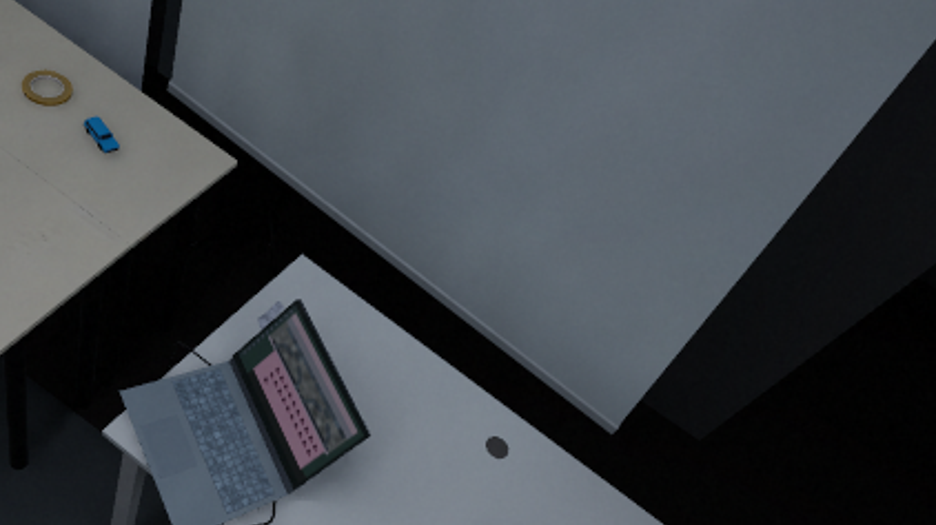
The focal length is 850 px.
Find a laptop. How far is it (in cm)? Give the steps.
Position in the image: (222, 430)
Edges: (150, 470), (339, 373)
Apparent size = √((339 - 150)² + (470 - 373)²) = 212 px
Physical size ≈ 40.7 cm
Depth = focal length × physical size / apparent size = 850 × 40.7 / 212 = 163.2 cm
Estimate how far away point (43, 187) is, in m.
1.922
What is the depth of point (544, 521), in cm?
183.1
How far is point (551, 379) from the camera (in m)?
2.136
